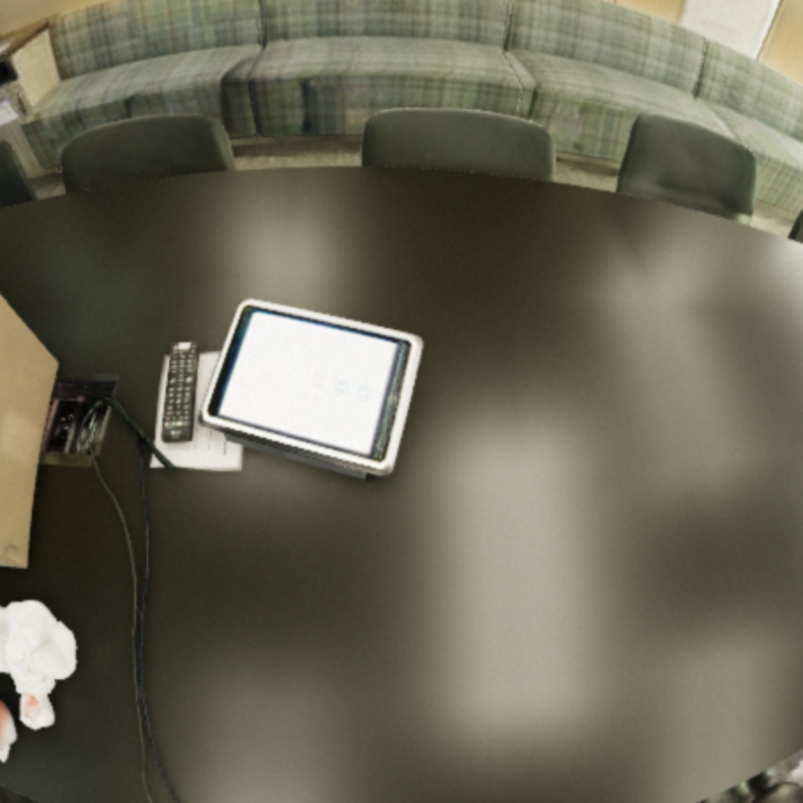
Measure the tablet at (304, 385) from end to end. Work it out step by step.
Real size ≈ 27.5 cm
Edges: (215, 363), (407, 411)
Size in the image = √((407 - 215)² + (411 - 363)²) = 198 px
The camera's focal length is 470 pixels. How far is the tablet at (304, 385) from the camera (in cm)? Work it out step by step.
Distance from the camera = focal length · real size / size in the image = 470 · 27.5 / 198 = 65.3 cm
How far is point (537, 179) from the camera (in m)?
0.961
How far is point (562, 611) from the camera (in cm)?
52.6
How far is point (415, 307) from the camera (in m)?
0.748
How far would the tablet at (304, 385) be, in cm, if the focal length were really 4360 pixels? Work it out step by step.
Distance from the camera = focal length · real size / size in the image = 4360 · 27.5 / 198 = 605.6 cm
